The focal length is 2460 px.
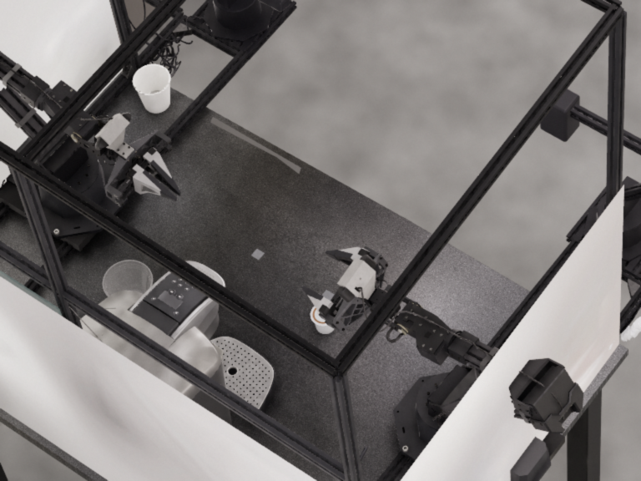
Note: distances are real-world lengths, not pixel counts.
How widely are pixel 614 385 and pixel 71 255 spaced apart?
1307 mm

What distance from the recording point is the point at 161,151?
4.571 m

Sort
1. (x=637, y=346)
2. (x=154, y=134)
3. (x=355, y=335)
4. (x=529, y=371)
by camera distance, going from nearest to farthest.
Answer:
(x=355, y=335), (x=529, y=371), (x=154, y=134), (x=637, y=346)

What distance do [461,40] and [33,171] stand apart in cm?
242.1

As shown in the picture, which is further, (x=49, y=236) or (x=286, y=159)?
(x=286, y=159)

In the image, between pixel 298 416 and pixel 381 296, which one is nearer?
pixel 381 296

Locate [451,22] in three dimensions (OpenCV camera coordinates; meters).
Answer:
(0.317, -0.530, 5.978)

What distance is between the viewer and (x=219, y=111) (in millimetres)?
5896

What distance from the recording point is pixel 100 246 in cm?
483.5

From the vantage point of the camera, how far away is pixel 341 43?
5.973 meters

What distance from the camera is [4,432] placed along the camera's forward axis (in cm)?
547.9

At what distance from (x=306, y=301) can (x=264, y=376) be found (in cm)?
19.6

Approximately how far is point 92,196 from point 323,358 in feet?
4.693

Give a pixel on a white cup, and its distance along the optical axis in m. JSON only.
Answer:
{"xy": [156, 78], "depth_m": 4.989}

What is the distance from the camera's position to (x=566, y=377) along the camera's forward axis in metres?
4.152

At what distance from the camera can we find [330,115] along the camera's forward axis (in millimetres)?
5861

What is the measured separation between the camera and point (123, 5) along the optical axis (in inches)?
191.40

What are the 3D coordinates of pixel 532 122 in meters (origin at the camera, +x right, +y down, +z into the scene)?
(0.313, -0.175, 3.643)
